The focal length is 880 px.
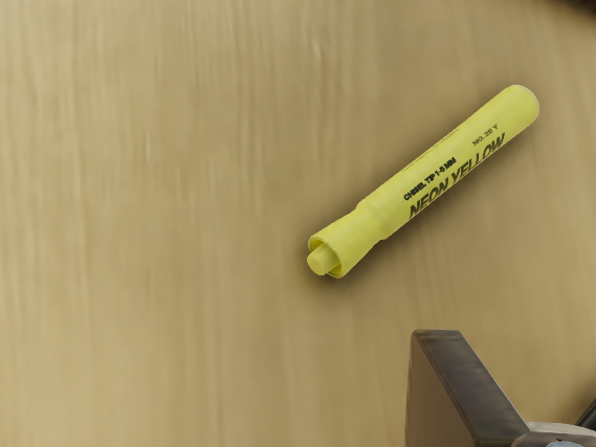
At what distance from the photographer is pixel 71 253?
30.8 cm

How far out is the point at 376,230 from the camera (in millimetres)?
327

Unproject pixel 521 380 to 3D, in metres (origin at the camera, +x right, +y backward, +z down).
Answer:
(0.085, -0.342, 0.060)

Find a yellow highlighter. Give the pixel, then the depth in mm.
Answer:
(486, 126), 356 mm

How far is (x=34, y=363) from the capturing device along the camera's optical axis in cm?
29.1

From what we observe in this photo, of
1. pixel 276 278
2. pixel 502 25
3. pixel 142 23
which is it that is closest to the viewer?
pixel 276 278

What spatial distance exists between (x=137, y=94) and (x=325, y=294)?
10.4cm

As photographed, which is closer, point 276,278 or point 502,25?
point 276,278

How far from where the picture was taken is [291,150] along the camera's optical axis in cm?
34.8

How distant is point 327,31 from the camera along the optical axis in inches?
14.65

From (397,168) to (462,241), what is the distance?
39 mm

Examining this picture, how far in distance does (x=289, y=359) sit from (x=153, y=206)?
7.5 centimetres

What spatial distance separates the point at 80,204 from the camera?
315mm

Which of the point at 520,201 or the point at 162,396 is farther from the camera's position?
the point at 520,201

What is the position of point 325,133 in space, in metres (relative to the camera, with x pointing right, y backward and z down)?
(0.011, -0.355, -0.036)

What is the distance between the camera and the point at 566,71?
401 millimetres

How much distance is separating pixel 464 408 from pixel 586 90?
1.053ft

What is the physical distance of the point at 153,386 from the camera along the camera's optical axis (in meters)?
0.30
